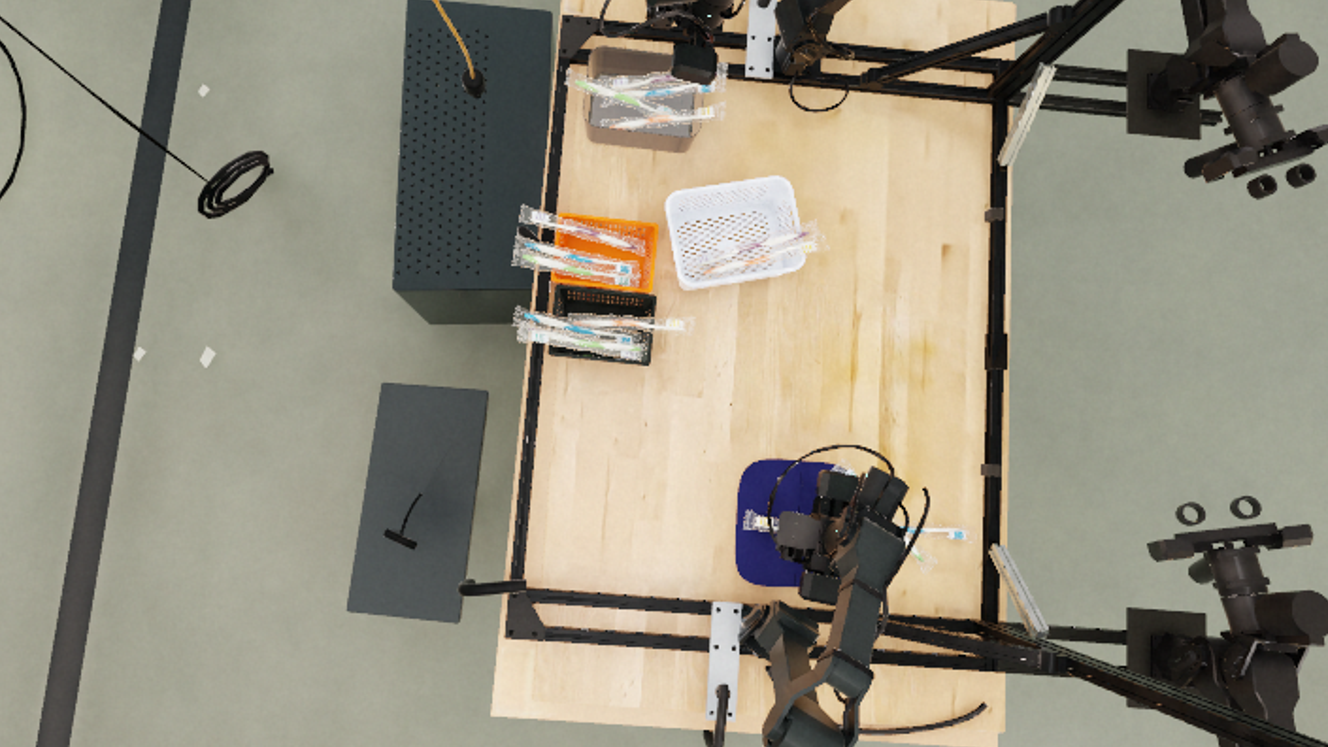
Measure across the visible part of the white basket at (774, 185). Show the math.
Actual span ~ 20.6 cm
Edge pixels: (672, 242), (799, 221)
Span in the image = sqrt((799 - 672)**2 + (242 - 221)**2) = 129 px
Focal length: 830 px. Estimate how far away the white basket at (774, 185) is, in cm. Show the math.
Distance from the camera = focal length * actual span / span in the image = 830 * 20.6 / 129 = 132.5 cm
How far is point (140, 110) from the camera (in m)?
2.100
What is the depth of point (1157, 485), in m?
2.110
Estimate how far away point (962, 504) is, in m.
1.323
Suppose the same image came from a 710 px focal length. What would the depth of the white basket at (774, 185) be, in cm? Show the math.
Distance from the camera = focal length * actual span / span in the image = 710 * 20.6 / 129 = 113.4 cm
